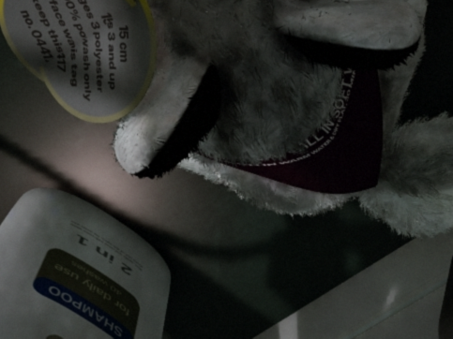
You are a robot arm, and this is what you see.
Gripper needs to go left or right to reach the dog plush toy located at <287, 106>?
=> right
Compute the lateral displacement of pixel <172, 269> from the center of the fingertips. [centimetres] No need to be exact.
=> left: 3
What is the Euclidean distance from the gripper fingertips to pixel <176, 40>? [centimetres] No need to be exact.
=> 4
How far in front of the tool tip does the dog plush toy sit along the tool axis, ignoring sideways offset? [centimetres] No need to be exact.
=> 3
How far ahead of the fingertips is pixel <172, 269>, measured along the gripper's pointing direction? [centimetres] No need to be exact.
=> 12
